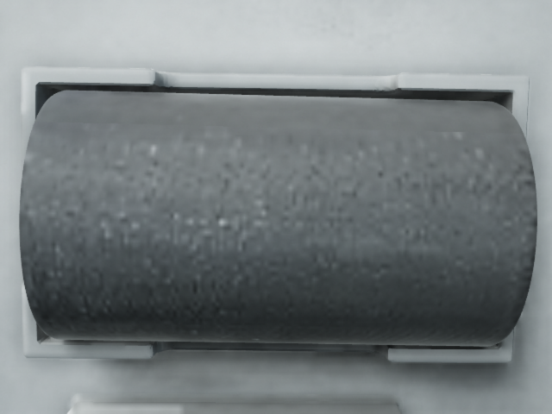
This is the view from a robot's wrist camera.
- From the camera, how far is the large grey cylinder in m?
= 0.068
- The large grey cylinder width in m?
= 0.031
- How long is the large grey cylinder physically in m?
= 0.057
